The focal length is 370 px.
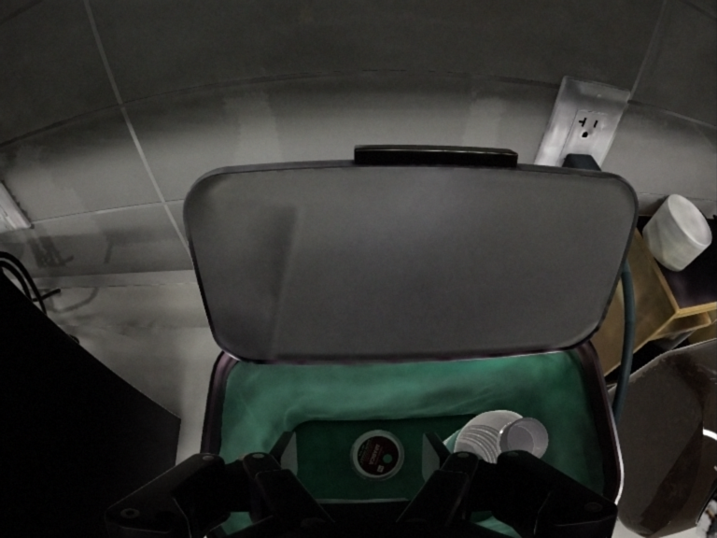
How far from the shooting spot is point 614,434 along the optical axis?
167mm

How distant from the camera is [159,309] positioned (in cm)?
41.0

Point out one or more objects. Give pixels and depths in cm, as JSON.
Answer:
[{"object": "small white round container", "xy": [667, 236], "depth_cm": 24.7}, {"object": "coffee pod", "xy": [380, 458], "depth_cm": 31.3}]

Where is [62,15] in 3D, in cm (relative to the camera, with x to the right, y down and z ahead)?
(-19.9, -17.1, 14.8)

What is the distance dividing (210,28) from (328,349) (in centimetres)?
20.9

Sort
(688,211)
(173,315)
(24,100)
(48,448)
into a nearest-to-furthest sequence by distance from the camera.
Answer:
1. (48,448)
2. (24,100)
3. (688,211)
4. (173,315)

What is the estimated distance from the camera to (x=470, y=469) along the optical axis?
4.37 inches

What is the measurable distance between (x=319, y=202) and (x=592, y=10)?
23.0 cm

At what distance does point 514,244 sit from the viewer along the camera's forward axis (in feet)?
0.544

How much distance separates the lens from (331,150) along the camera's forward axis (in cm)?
27.1

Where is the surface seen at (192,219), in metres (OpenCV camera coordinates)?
(-0.077, -0.023, 0.159)

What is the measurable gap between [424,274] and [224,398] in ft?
0.445

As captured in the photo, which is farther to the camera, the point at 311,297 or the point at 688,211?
the point at 688,211

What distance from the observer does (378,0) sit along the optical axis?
18.0cm

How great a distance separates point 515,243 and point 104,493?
345 millimetres

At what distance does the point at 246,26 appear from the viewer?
0.187 meters

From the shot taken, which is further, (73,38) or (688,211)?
(688,211)

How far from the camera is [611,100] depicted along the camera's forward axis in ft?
0.726
